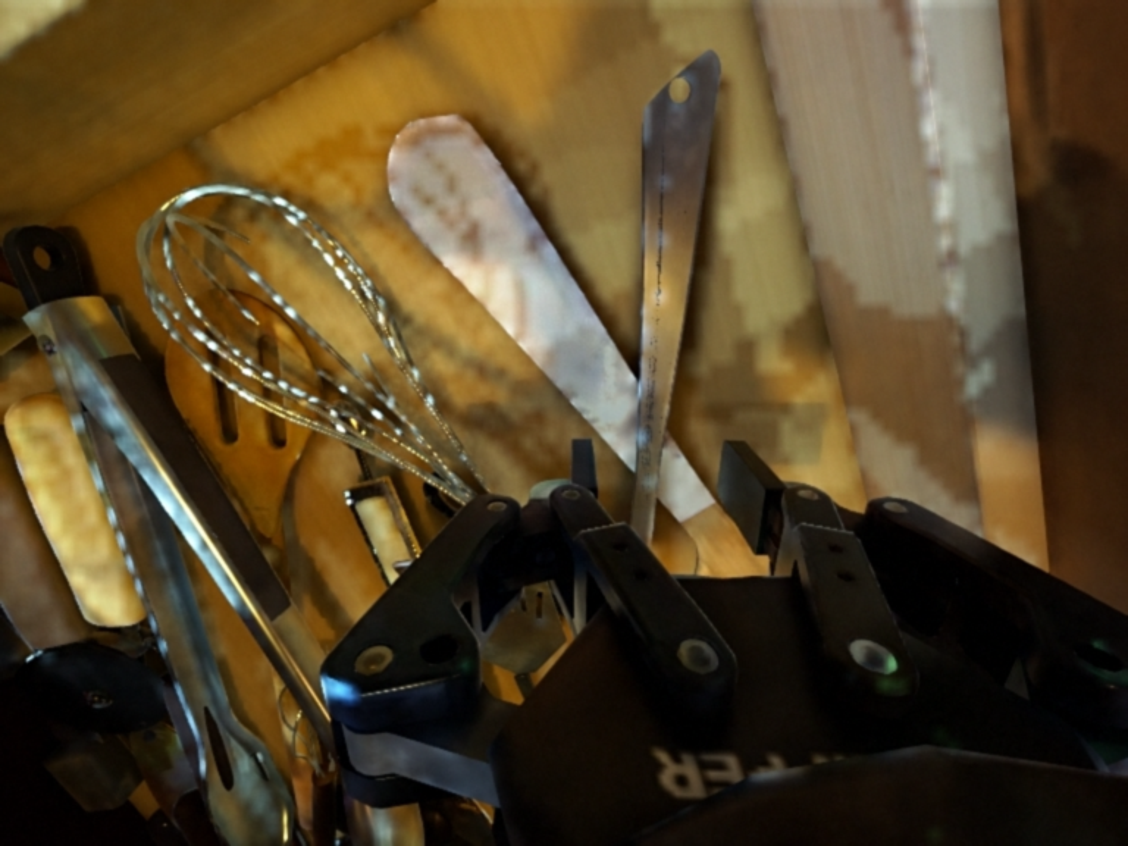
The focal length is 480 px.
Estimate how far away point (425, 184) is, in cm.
16.2
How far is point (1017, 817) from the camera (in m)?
0.032
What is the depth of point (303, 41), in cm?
13.8
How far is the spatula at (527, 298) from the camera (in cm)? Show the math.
Physical span ≈ 14.1 cm
Edges: (405, 127), (635, 449)
Apparent span = sqrt((635 - 405)^2 + (449 - 127)^2) = 396 px
Distance = focal length * physical span / apparent span = 480 * 14.1 / 396 = 17.1 cm
